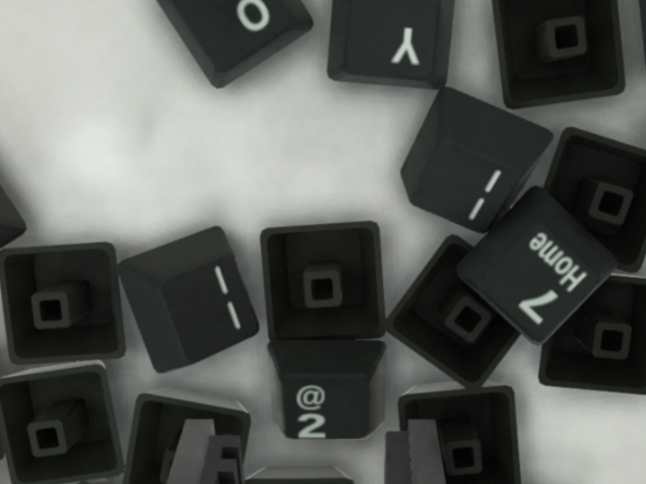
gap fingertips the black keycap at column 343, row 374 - 15 mm.
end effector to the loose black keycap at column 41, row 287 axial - 31 mm.
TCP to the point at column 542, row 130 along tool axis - 33 mm.
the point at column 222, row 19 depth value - 118 mm.
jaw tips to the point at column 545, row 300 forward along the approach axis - 19 mm.
